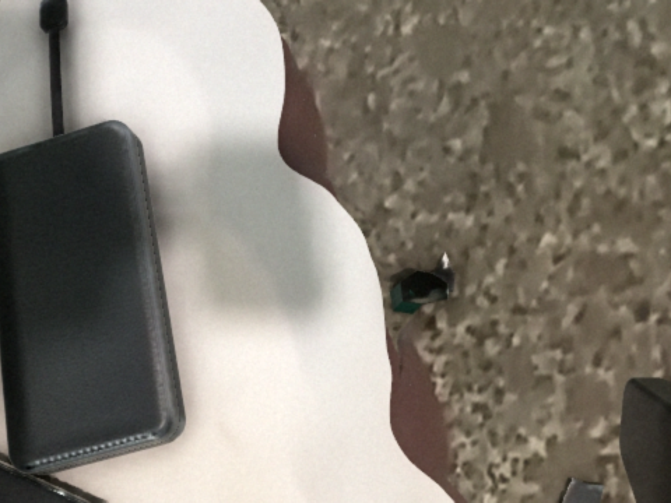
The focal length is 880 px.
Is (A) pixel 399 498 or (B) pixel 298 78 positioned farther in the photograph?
(B) pixel 298 78

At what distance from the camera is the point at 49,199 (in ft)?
1.234

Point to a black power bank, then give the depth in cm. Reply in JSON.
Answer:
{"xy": [108, 355], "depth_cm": 34.9}

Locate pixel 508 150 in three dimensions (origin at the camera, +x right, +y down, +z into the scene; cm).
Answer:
(7.2, -4.2, 36.5)

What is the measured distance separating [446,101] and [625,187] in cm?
8.3

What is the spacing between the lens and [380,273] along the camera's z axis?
360 mm

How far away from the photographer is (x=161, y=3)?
0.422 meters

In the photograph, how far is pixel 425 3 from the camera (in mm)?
394

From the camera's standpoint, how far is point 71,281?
362mm

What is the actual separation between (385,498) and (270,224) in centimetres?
12.3

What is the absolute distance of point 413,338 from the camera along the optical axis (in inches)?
13.73

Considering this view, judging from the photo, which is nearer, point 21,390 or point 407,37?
point 21,390

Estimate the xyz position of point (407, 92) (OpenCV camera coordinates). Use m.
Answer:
(0.031, -0.069, 0.382)

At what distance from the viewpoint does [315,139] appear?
1.260 feet

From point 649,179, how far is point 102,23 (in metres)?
0.262

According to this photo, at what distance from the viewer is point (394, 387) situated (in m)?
0.344

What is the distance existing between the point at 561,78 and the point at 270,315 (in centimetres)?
15.7

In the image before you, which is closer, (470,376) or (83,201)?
(470,376)
